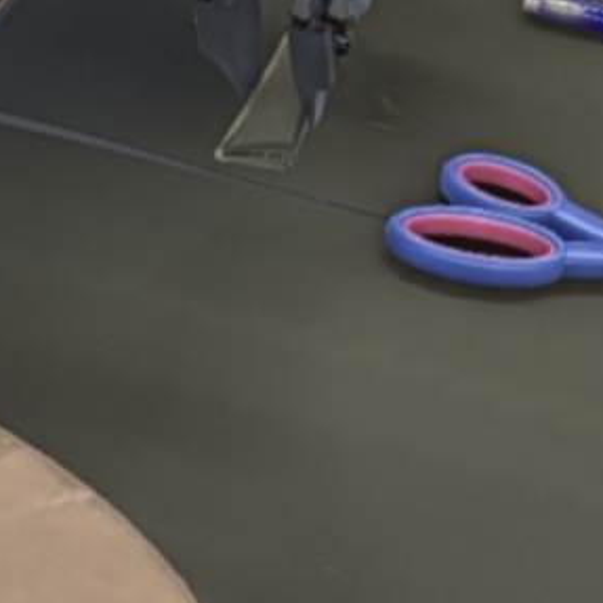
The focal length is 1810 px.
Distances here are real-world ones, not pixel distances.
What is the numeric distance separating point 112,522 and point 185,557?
0.029 meters

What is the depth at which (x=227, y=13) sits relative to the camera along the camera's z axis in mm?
558

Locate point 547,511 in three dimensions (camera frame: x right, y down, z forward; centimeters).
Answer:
(8.1, 6.9, 59.1)

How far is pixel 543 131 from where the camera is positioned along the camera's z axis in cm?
73.4

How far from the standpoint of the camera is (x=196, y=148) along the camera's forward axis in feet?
2.354

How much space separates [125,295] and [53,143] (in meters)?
0.091

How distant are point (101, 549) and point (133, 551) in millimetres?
10

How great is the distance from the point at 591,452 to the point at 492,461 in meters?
0.034

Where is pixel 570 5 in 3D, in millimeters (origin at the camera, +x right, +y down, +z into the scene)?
(117, -128, 780)

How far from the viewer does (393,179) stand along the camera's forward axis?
0.708 meters

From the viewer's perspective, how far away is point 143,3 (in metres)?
0.787

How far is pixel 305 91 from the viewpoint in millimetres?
577

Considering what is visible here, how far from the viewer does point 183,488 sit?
59.2cm

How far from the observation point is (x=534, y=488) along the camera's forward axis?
59.8 centimetres

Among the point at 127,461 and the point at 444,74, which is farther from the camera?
the point at 444,74
